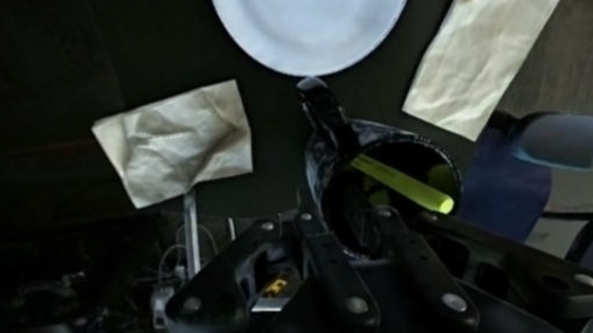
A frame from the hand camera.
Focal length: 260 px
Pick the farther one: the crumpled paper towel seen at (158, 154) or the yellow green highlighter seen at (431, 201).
crumpled paper towel

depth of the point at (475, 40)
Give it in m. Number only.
0.30

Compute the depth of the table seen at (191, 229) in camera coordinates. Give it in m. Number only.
0.27

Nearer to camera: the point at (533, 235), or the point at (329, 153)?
point at (329, 153)

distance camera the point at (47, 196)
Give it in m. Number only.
0.96

